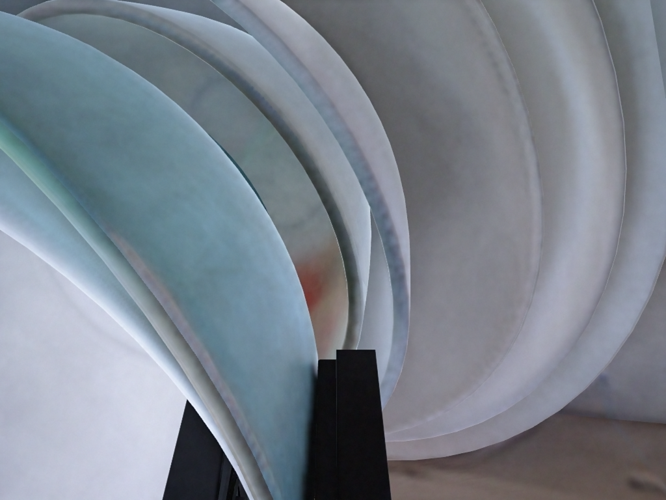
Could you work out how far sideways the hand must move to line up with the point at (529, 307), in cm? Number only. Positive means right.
+5.1
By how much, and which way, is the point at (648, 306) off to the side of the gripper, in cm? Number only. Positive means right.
+9.8
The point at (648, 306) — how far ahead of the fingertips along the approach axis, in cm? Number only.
7.5
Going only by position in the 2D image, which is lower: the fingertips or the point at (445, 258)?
The fingertips
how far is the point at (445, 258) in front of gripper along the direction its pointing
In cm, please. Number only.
6.6
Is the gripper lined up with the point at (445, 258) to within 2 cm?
No
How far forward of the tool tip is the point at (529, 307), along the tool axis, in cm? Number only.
3.8
